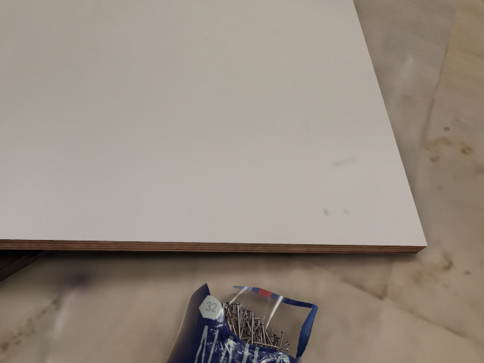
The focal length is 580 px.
In the photo, the spot at column 103, row 176 is found to the left of the gripper.
The spot at column 103, row 176 appears at a camera distance of 50 centimetres.
The gripper's vertical error to the spot at column 218, row 361, expressed in its own frame, is 24 centimetres down.
